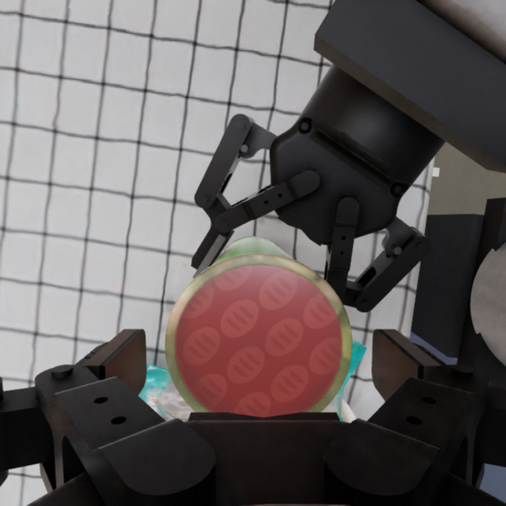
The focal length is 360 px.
(1) pointing line of jaws within 3 centimetres of point (254, 205)
Solution: no
(2) vertical distance from gripper axis to point (369, 267) (end-effector frame)?
Solution: 1.9 centimetres up
(3) fingertips to point (369, 267), forward component along the gripper's axis only?
Solution: around 9.9 centimetres
(4) Approach-axis distance from fingertips to point (254, 205), please.
Solution: around 7.4 centimetres
(5) Give me the fingertip distance to point (197, 273).
Solution: around 10.4 centimetres
(6) what's the side-to-side gap from the fingers to point (369, 267)
Solution: 7.4 centimetres right
